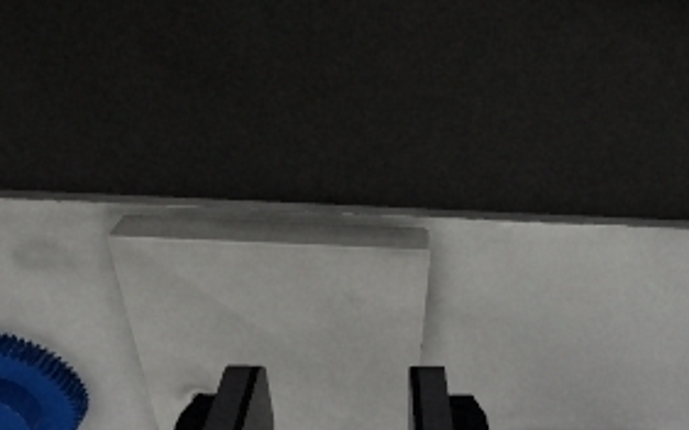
Which is the closer of the two, the point at (421, 101) or the large blue gear located at (3, 406)? Use a full sentence. Out of the point at (421, 101) and the large blue gear located at (3, 406), closest to the camera is the point at (421, 101).
Can you estimate how far the large blue gear located at (3, 406) is from the point at (174, 282)? Use a full sentence. A string stretched from the point at (174, 282) to the large blue gear located at (3, 406) would measure 0.093 m.
How far away from the viewer does the point at (52, 392) sit? Use a full sentence. From the lens, the point at (52, 392) is about 0.240 m away.
What depth does the camera see the point at (311, 162) at? Use a full sentence. From the look of it, the point at (311, 162) is 0.195 m from the camera.
Guess how far the point at (174, 282) is from the lens. Tell me briefly. The depth of the point at (174, 282) is 0.201 m.
